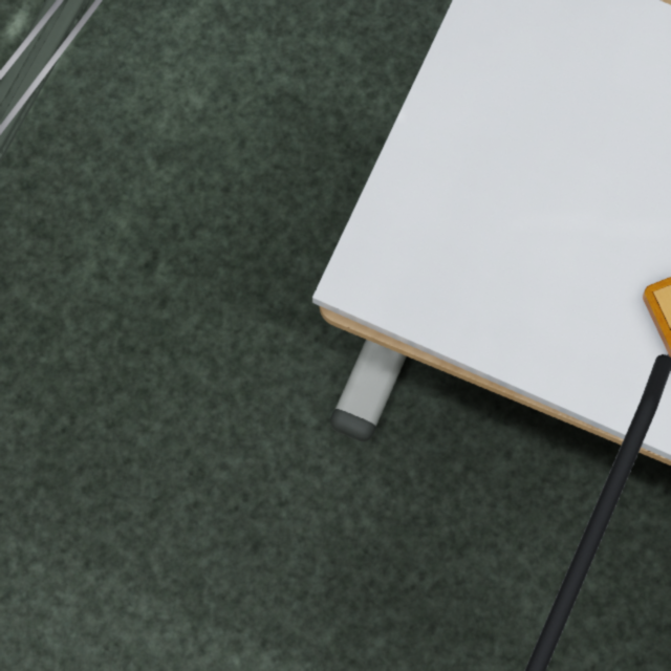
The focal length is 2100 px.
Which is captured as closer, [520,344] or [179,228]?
[520,344]

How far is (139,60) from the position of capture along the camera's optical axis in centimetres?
308.3

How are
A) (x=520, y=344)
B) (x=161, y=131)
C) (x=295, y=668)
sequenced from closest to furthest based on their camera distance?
1. (x=520, y=344)
2. (x=295, y=668)
3. (x=161, y=131)

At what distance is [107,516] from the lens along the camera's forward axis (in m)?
2.895

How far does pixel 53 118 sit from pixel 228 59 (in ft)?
0.885

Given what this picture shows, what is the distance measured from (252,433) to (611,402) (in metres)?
0.739

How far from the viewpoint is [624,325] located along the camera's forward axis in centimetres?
235.2

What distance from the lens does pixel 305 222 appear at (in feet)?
9.894

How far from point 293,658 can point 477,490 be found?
34.6 cm

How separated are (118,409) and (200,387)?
4.66 inches

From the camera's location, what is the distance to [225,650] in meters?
2.845

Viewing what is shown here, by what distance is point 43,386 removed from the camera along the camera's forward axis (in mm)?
2945

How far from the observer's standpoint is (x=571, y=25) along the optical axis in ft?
8.045

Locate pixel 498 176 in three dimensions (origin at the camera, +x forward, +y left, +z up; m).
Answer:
(2.400, -0.187, 0.182)

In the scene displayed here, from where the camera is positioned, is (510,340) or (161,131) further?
(161,131)

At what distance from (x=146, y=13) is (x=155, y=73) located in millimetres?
98

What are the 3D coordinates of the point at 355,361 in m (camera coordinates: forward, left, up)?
(2.959, -0.029, -0.036)

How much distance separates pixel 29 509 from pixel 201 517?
0.781ft

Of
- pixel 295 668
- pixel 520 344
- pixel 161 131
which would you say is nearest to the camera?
pixel 520 344

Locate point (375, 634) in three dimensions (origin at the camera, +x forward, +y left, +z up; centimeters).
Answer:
(285.3, -5.5, -40.7)

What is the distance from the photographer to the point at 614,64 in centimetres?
243.9

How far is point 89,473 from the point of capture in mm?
2912

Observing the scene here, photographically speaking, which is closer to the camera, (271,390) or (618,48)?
(618,48)
